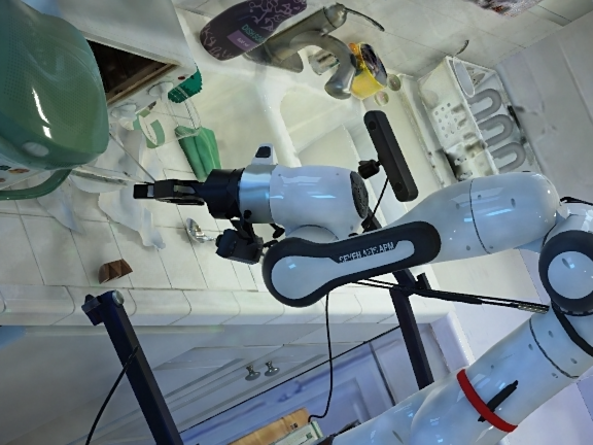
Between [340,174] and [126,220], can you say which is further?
[126,220]

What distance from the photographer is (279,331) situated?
318.2 centimetres

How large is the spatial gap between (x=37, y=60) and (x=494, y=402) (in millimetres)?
803

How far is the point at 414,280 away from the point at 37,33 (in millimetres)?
1056

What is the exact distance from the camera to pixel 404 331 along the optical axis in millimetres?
2980

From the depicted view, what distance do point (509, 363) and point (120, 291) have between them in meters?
0.591

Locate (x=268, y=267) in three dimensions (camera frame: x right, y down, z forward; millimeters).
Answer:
(-40, 63, 2373)

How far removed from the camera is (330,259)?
234.8 centimetres

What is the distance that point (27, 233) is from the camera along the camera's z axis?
238.1 cm

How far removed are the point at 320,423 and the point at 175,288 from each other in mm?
1159

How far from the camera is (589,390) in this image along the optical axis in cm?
408.7

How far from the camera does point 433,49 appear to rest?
3946 mm

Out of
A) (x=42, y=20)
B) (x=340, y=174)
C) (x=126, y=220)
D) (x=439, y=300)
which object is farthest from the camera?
(x=439, y=300)

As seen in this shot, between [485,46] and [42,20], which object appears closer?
[42,20]

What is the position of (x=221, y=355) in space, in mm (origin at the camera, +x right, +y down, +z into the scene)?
(-142, 254, 3195)

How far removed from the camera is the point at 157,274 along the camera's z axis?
2.632 metres

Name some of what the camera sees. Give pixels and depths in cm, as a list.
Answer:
- purple dish soap bottle [222, 35]: 311.8 cm
- dish rack [445, 99]: 394.5 cm

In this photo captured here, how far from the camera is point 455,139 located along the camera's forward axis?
3.939m
